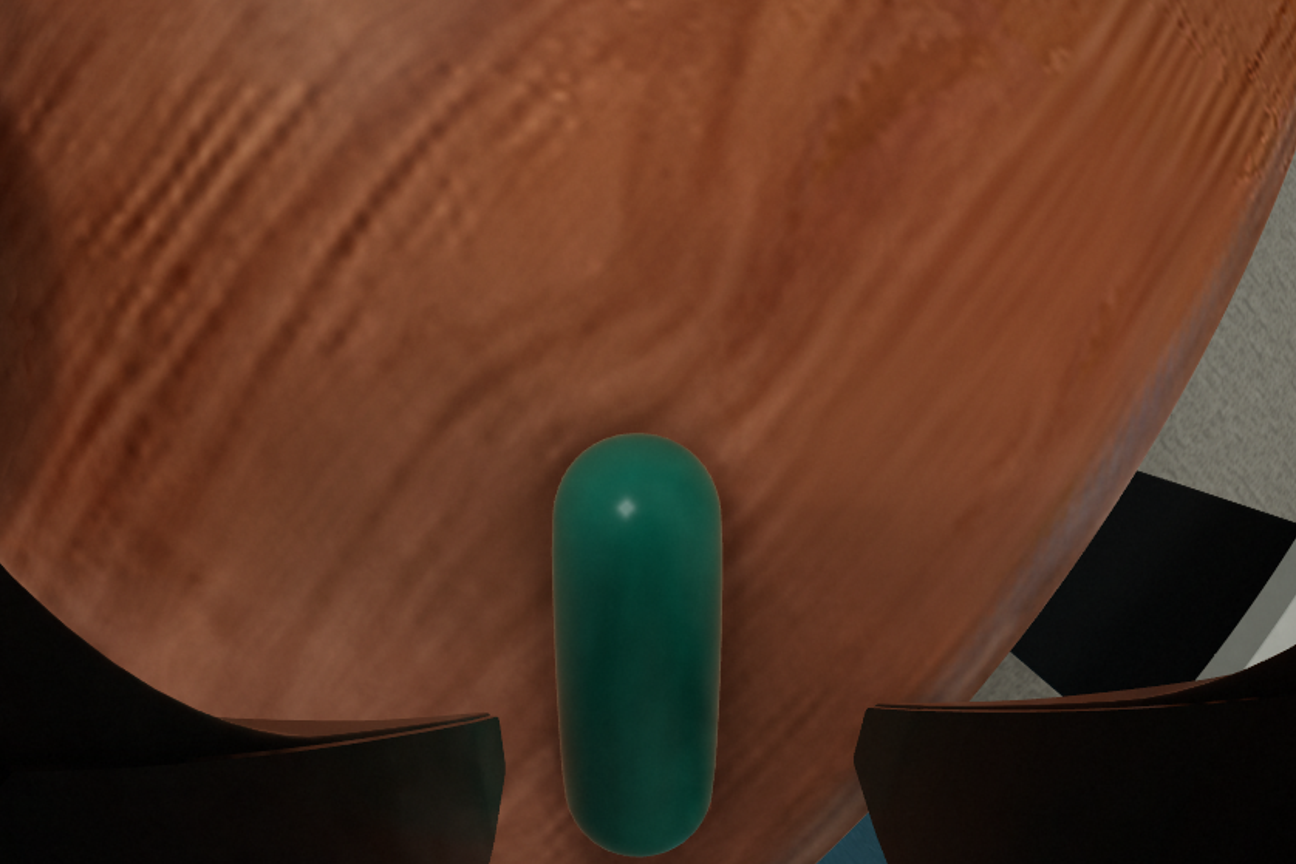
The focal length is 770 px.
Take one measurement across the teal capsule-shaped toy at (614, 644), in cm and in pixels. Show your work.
Actual span ≈ 2.4 cm
Edge pixels: (555, 644), (720, 644)
Span in pixels = 720 − 555 = 165 px
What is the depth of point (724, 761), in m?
0.129
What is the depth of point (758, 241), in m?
0.123
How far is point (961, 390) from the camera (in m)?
0.126
